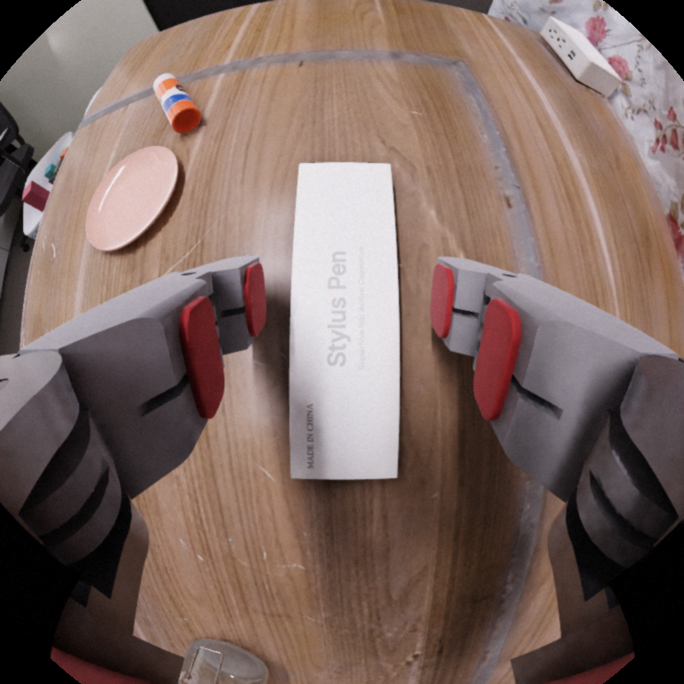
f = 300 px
In camera coordinates, the pink disc @ <132, 205> has a depth of 180 millimetres.
In camera coordinates, the long white box @ <354, 399> has a depth of 153 millimetres.
In camera coordinates, pixel <489, 197> has a depth of 179 millimetres.
In camera coordinates, pixel <341, 352> has a depth of 155 millimetres.
In camera coordinates, pixel <62, 297> has a depth of 178 millimetres.
In camera coordinates, pixel <584, 126> has a depth of 189 millimetres.
The vector from the long white box @ <354, 399> to the pink disc @ <132, 205> has a length of 227 millimetres.
When pixel <299, 575> and pixel <100, 138> are compared by distance to the camera, the closer is pixel <299, 575>.
